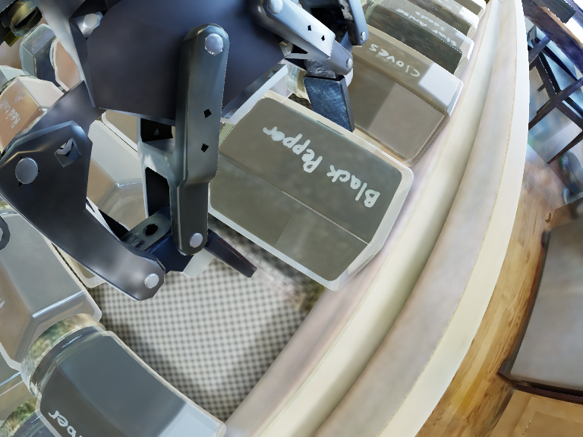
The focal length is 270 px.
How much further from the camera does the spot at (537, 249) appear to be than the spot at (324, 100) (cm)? 89.2
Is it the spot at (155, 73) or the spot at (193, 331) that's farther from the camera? spot at (193, 331)
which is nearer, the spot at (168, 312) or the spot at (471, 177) spot at (471, 177)
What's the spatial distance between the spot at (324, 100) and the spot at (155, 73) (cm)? 9.6
